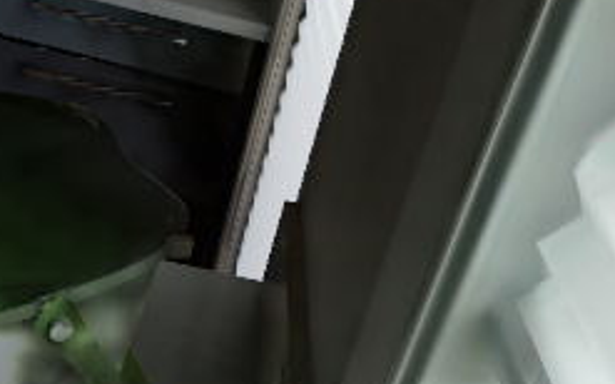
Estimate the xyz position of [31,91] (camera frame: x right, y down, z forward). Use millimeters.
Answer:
(-649, -235, 2023)

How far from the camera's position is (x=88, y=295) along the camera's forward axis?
0.519 m

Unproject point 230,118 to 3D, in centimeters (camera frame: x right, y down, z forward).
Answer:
(-18.7, -17.6, 208.5)

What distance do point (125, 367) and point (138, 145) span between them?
58.23 inches

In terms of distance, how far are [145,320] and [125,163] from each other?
272mm

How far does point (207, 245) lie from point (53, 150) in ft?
5.301

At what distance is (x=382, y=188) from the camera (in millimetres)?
582

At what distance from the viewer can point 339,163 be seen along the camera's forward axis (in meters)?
0.764

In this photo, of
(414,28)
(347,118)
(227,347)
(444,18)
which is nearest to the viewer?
(444,18)

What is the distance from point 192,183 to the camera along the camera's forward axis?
2155mm

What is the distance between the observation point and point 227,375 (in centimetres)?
81.7

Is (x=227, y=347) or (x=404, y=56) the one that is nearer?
(x=404, y=56)

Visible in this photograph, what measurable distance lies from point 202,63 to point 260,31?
155 mm

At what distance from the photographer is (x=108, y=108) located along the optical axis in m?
2.054

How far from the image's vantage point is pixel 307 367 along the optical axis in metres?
0.682

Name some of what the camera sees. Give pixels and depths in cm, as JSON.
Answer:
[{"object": "compost bin", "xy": [21, 258], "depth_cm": 51.8}, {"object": "drawer", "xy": [100, 26], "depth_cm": 196.7}]

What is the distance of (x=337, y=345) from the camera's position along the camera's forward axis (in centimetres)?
61.0

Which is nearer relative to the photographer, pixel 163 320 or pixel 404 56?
pixel 404 56
